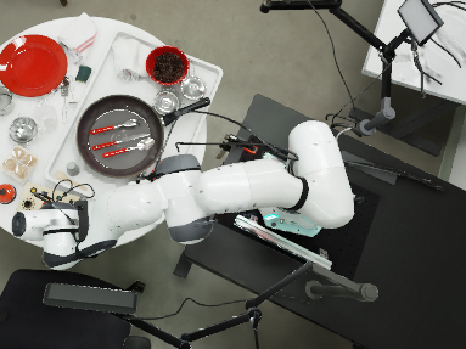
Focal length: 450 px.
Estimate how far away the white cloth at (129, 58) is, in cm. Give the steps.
Physical size ≈ 15.6 cm
Edges: (128, 78), (132, 38)
Apparent size = sqrt((132 - 128)^2 + (78 - 38)^2) = 40 px
Distance from the camera = focal length * physical size / apparent size = 450 * 15.6 / 40 = 175.5 cm
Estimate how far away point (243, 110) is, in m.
2.523
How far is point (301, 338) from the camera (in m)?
2.204
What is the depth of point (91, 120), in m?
1.659
